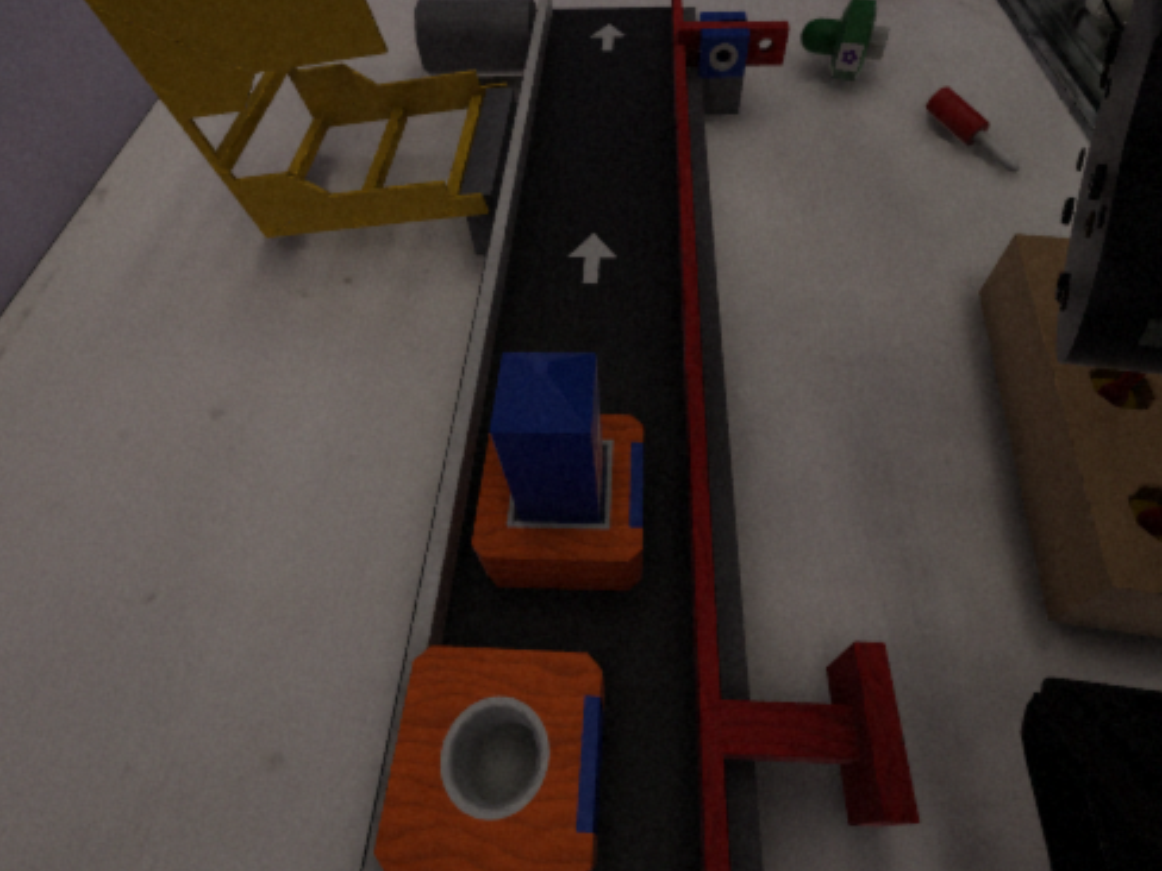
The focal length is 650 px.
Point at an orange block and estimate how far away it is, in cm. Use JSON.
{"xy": [498, 757], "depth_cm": 22.0}
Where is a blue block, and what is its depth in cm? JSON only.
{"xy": [544, 424], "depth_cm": 19.1}
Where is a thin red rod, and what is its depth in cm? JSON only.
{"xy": [1153, 519], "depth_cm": 25.4}
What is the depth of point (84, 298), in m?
0.402
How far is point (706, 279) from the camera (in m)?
0.351
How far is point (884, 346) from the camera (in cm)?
35.9
